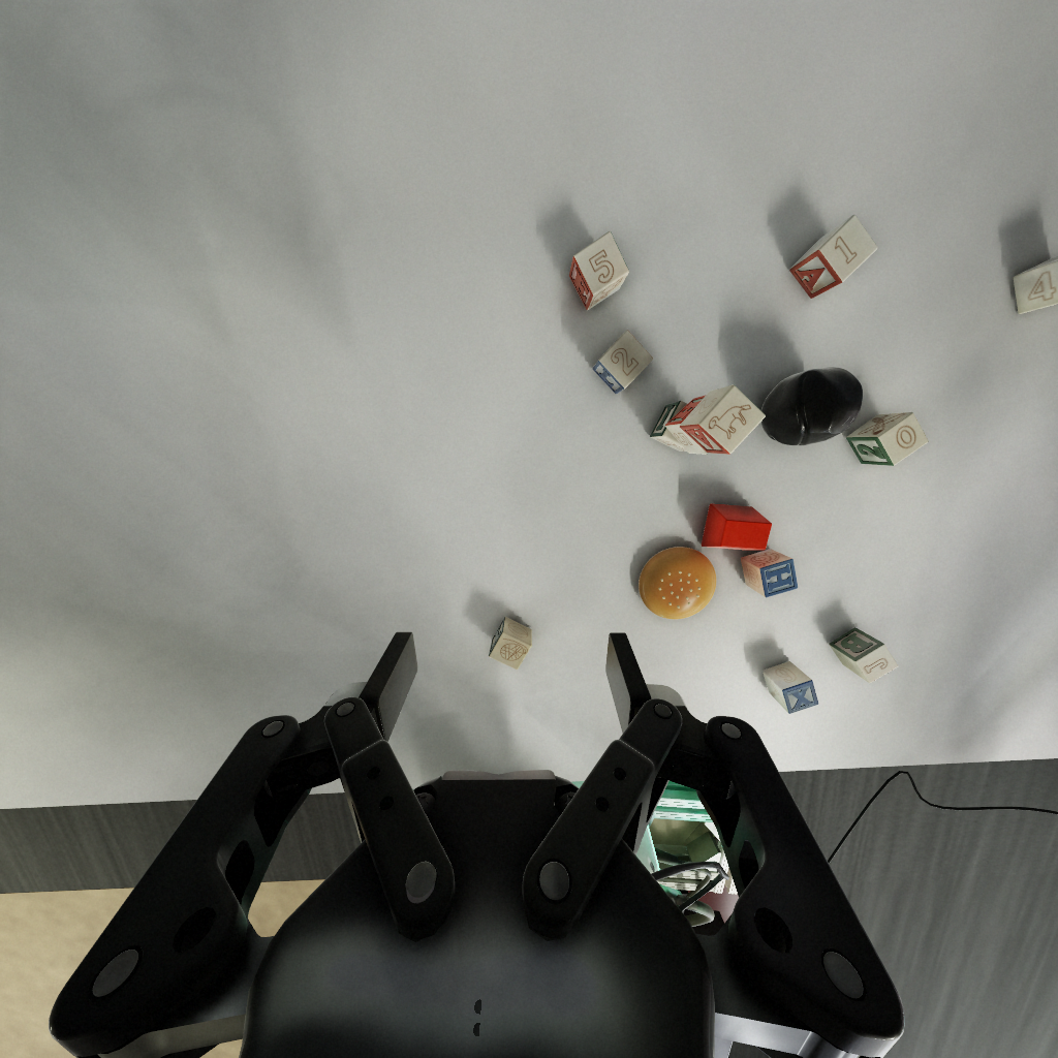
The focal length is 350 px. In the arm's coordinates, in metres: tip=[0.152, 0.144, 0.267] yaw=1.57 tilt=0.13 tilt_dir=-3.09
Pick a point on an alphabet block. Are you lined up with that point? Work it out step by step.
Alphabet block: at (772, 579)
Going straight down, the gripper lands at: (521, 540)
Error right in the image ≈ 0.220 m
Error up in the image ≈ -0.027 m
Image right, in the arm's axes = (cos(yaw), sin(yaw)) = (cos(1.57), sin(1.57)) = (0.001, 1.000)
Image up, in the arm's axes = (-sin(yaw), cos(yaw)) = (-1.000, 0.001)
Move = error right × image right + error up × image up = 0.220 × (0.001, 1.000) + (-0.027) × (-1.000, 0.001) = (0.027, 0.220) m
Target = tip + move = (0.152, 0.144) + (0.027, 0.220) = (0.179, 0.364) m
Length of the move = √(0.027² + 0.220²) = 0.222 m
Lined up (within 0.02 m)? 0.222 ≥ 0.02, so no
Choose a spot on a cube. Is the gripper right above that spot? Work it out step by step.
Cube: at (836, 262)
Going straight down, the gripper lands at: (521, 540)
Error right in the image ≈ 0.226 m
Error up in the image ≈ 0.214 m
Image right, in the arm's axes = (cos(yaw), sin(yaw)) = (cos(1.57), sin(1.57)) = (0.001, 1.000)
Image up, in the arm's axes = (-sin(yaw), cos(yaw)) = (-1.000, 0.001)
Move = error right × image right + error up × image up = 0.226 × (0.001, 1.000) + 0.214 × (-1.000, 0.001) = (-0.214, 0.226) m
Target = tip + move = (0.152, 0.144) + (-0.214, 0.226) = (-0.062, 0.370) m
Length of the move = √((-0.214)² + 0.226²) = 0.311 m
Lined up (within 0.02 m)? 0.311 ≥ 0.02, so no
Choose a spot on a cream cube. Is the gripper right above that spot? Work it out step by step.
Cream cube: at (873, 446)
Going straight down, the gripper lands at: (521, 540)
Error right in the image ≈ 0.290 m
Error up in the image ≈ 0.086 m
Image right, in the arm's axes = (cos(yaw), sin(yaw)) = (cos(1.57), sin(1.57)) = (0.001, 1.000)
Image up, in the arm's axes = (-sin(yaw), cos(yaw)) = (-1.000, 0.001)
Move = error right × image right + error up × image up = 0.290 × (0.001, 1.000) + 0.086 × (-1.000, 0.001) = (-0.086, 0.290) m
Target = tip + move = (0.152, 0.144) + (-0.086, 0.290) = (0.066, 0.434) m
Length of the move = √((-0.086)² + 0.290²) = 0.302 m
Lined up (within 0.02 m)? 0.302 ≥ 0.02, so no
